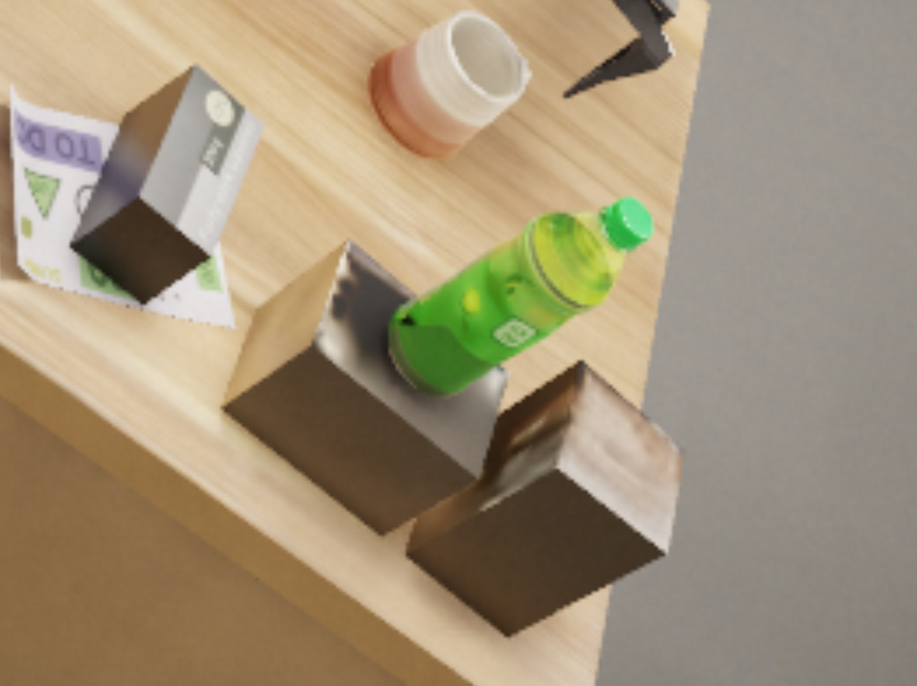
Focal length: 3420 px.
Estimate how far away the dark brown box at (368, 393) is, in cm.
229.6
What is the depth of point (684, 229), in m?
4.001
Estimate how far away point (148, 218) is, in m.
2.153
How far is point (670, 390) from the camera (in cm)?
383.3
